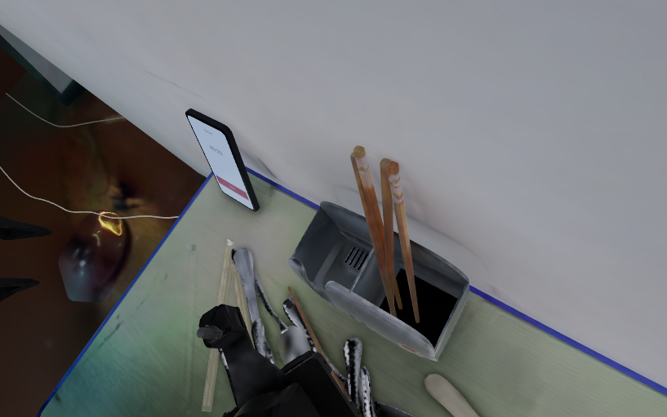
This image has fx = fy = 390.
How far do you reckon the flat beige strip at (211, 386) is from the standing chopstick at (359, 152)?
397 millimeters
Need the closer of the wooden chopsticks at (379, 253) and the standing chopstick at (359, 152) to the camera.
The standing chopstick
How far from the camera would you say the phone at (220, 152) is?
502 millimeters
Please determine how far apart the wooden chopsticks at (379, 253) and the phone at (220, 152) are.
266 millimeters
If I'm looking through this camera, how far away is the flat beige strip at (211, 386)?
500 millimeters
